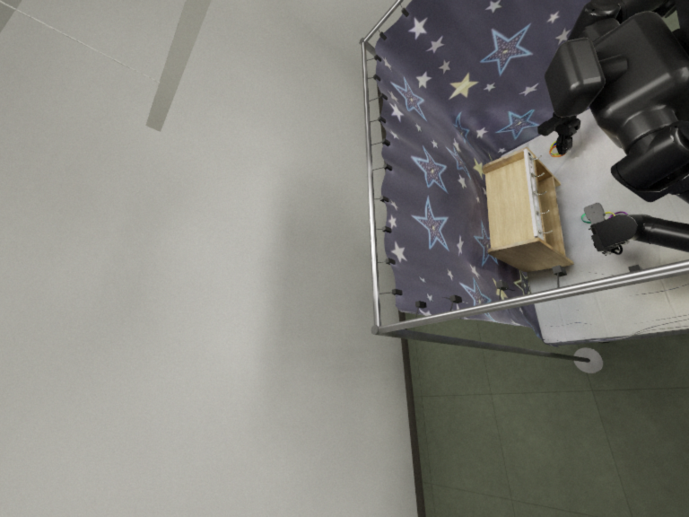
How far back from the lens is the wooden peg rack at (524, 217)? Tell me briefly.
1.21 m, roughly.
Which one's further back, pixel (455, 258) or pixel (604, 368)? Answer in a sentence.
Pixel (604, 368), it's more distant.
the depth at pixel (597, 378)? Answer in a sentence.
It's roughly 1.74 m from the lens.
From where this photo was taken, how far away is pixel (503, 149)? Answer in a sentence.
It's roughly 1.70 m from the lens.
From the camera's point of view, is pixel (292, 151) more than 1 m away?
Yes
